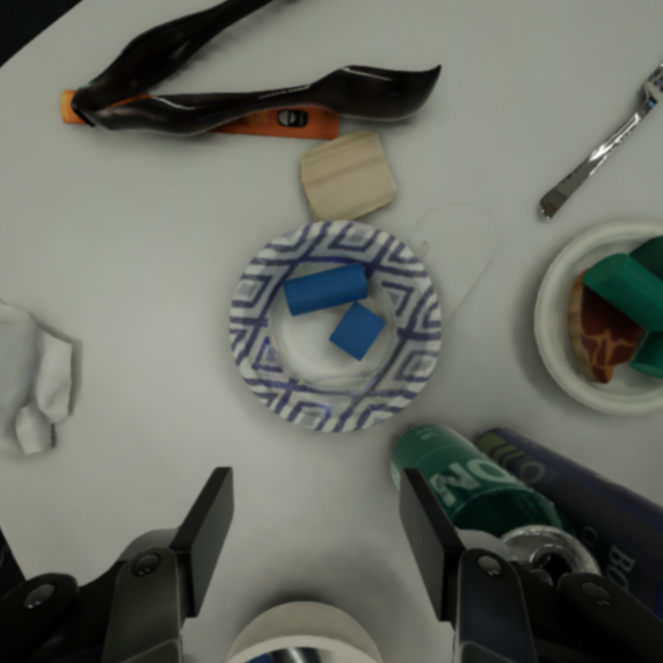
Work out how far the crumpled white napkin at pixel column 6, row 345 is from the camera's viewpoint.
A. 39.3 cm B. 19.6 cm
B
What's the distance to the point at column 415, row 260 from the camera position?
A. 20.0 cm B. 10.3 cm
A
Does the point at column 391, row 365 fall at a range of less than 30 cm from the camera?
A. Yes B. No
A
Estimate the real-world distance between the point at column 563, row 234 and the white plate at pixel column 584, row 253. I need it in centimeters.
2.4 cm
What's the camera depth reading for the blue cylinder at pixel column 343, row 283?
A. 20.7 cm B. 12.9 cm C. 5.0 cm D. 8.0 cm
A
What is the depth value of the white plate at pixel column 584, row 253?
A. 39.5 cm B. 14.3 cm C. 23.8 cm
C
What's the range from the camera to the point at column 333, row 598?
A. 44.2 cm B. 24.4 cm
B
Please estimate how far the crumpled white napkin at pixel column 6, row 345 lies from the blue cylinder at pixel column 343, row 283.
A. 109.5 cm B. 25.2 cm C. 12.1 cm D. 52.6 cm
B
